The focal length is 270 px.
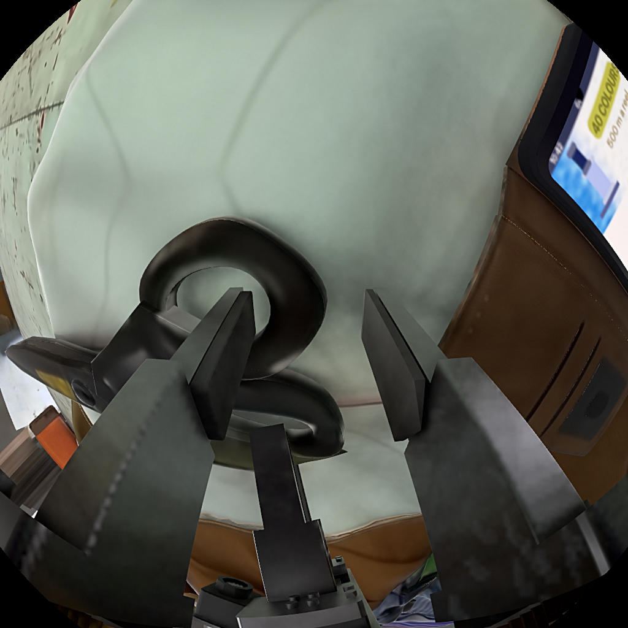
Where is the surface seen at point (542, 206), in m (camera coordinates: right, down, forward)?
(0.080, -0.037, 0.065)

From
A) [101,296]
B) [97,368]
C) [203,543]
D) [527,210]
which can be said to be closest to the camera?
[527,210]

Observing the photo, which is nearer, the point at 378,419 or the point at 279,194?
the point at 279,194

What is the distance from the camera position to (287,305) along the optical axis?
75 mm

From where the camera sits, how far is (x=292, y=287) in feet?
0.24

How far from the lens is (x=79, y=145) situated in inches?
3.27

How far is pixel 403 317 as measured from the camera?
0.06 m

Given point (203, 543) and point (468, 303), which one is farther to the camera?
point (203, 543)

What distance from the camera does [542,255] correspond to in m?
0.07

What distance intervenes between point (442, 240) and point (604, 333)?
0.317ft

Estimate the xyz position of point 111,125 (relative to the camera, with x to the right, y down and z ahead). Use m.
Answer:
(-0.094, -0.087, 0.077)

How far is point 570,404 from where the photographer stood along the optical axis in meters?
0.08

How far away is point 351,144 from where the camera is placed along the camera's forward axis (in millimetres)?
64

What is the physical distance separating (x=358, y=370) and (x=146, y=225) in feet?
0.33

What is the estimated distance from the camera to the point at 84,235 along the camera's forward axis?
0.10 m

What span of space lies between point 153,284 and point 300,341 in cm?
5.2

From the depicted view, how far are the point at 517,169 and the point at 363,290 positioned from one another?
0.07 metres
